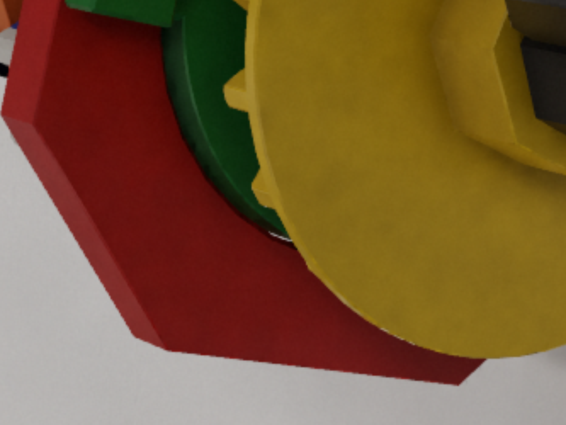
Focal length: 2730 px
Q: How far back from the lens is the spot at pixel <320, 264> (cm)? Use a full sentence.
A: The distance from the camera to the spot at pixel <320, 264> is 35.0 cm.
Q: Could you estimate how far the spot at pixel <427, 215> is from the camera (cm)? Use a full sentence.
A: The picture puts the spot at pixel <427, 215> at a depth of 35.8 cm.
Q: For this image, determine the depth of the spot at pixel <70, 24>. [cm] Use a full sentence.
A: The picture puts the spot at pixel <70, 24> at a depth of 36.3 cm.
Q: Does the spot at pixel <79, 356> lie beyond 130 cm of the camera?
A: No
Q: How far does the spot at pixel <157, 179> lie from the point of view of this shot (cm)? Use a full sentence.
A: The spot at pixel <157, 179> appears at a camera distance of 37.4 cm.
